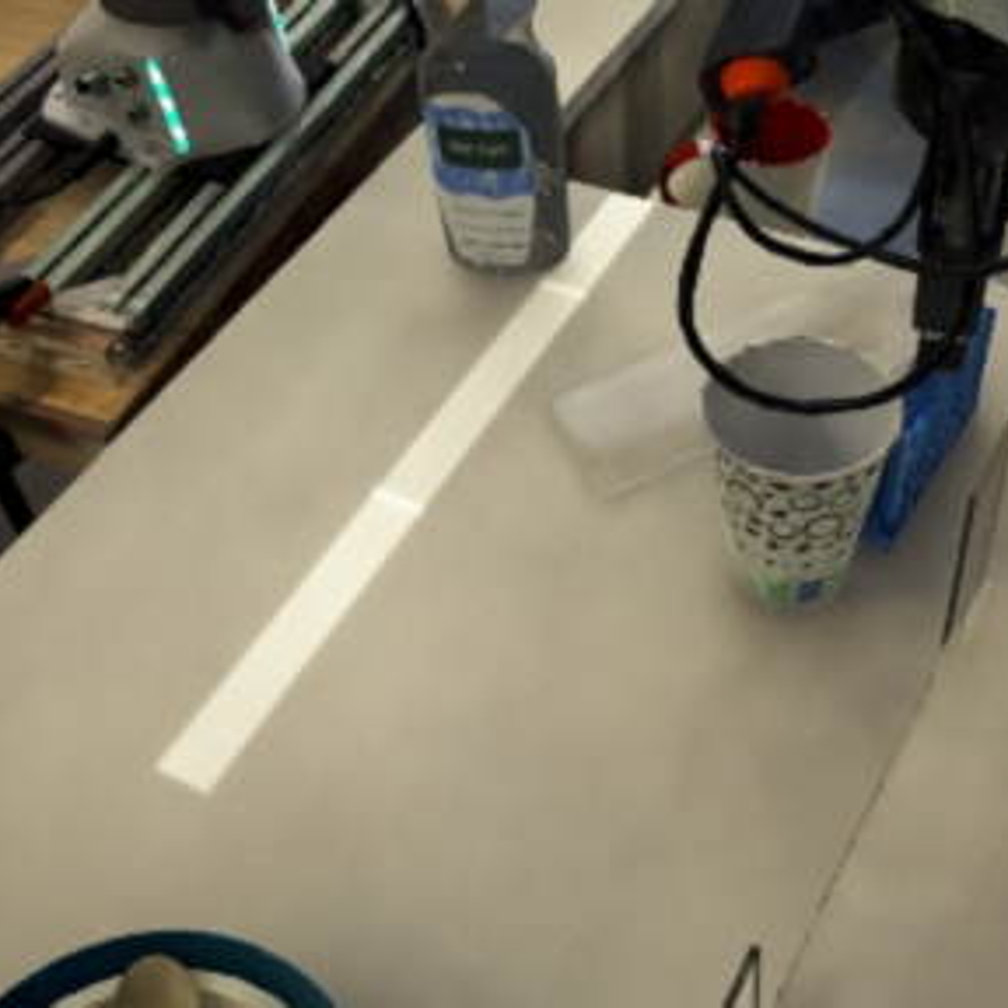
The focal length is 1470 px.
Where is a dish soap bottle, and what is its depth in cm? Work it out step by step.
Pixel: (512, 176)
Endpoints: (427, 144), (563, 127)
Span in the image = √((563 - 427)² + (144 - 127)²) = 137 px
Actual span ≈ 7.9 cm
Distance = focal length × actual span / span in the image = 1470 × 7.9 / 137 = 84.8 cm
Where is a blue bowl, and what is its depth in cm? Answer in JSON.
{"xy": [197, 946], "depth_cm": 55.9}
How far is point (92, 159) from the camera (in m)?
1.135
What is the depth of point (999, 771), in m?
0.493
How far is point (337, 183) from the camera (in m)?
1.220
